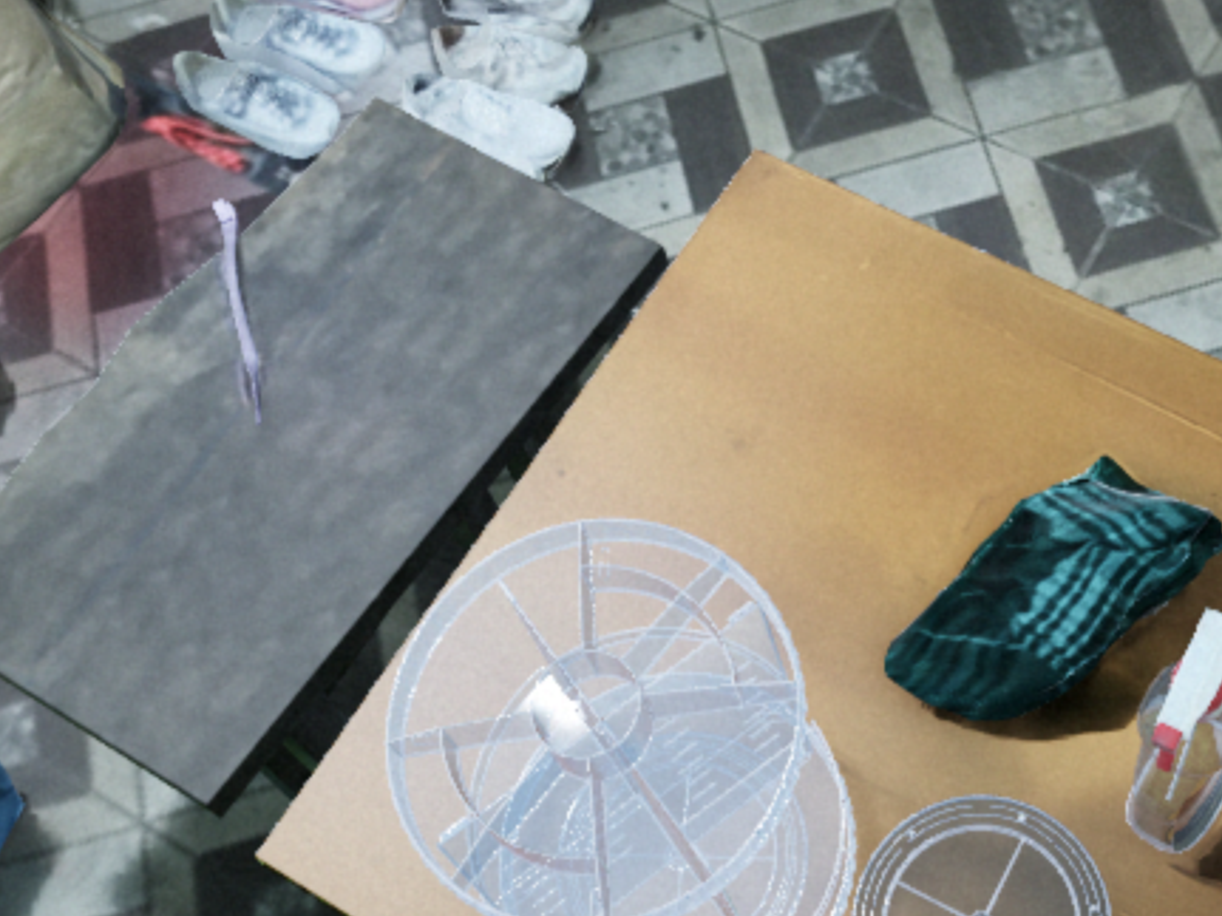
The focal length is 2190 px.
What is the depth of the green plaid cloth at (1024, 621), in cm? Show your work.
Physical span: about 21.1 cm
Endpoints: (938, 708), (1156, 490)
Span in pixels = sqrt((1156 - 938)^2 + (708 - 490)^2) = 308 px
Distance = focal length * physical span / span in pixels = 2190 * 21.1 / 308 = 150.0 cm
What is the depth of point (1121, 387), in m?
1.597
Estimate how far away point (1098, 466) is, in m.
1.563
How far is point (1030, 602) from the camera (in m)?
1.464
